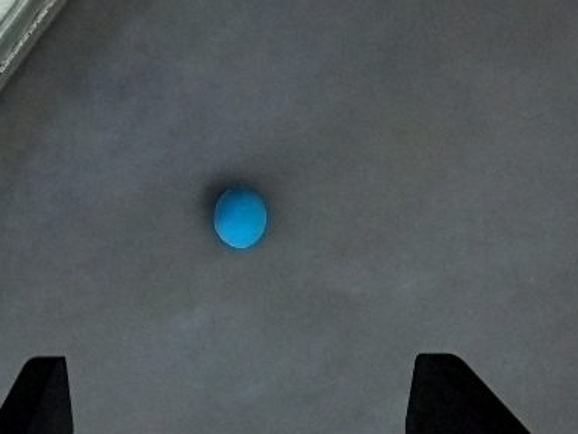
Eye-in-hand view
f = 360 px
Say the depth of pixel <106, 153>. Round it.
=> About 21 cm.
For this image, determine the depth of the blue ball at <247, 217>. Round it.
=> Roughly 21 cm.
Tell me how far into the scene pixel <170, 316> sits, measured from the camera. Round it.
=> Its depth is about 25 cm.
What's the distance to pixel <385, 374> from the camera position? Round it.
=> Approximately 31 cm.
